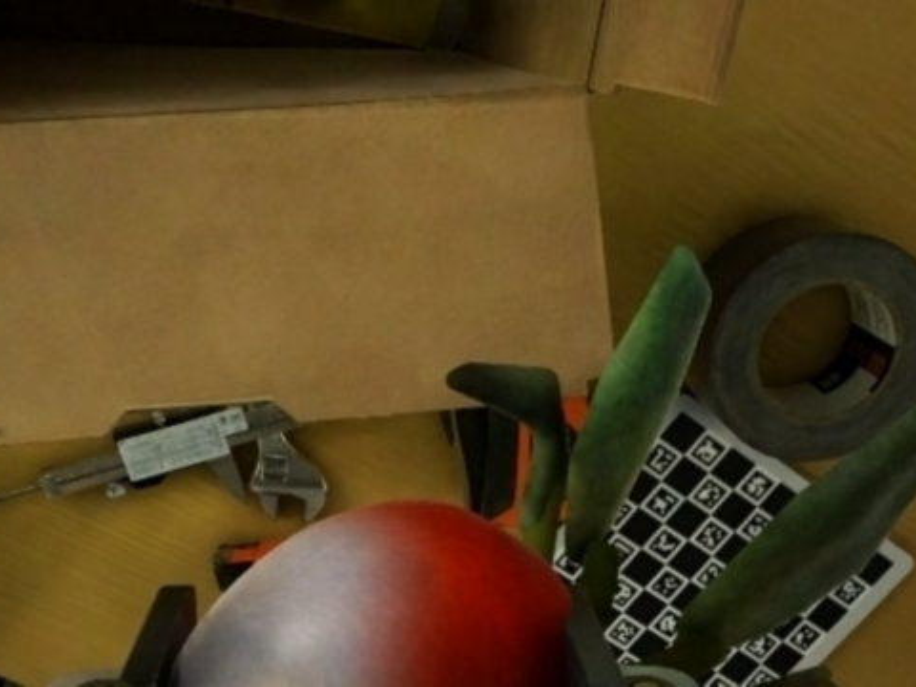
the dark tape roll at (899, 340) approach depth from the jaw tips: 13.2 in
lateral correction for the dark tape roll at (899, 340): right: 10.8 in
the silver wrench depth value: 22.5 in
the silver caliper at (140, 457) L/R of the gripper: left
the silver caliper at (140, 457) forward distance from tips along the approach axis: 13.5 in
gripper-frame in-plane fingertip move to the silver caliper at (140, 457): left: 4.9 in / down: 3.1 in
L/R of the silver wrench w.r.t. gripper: left
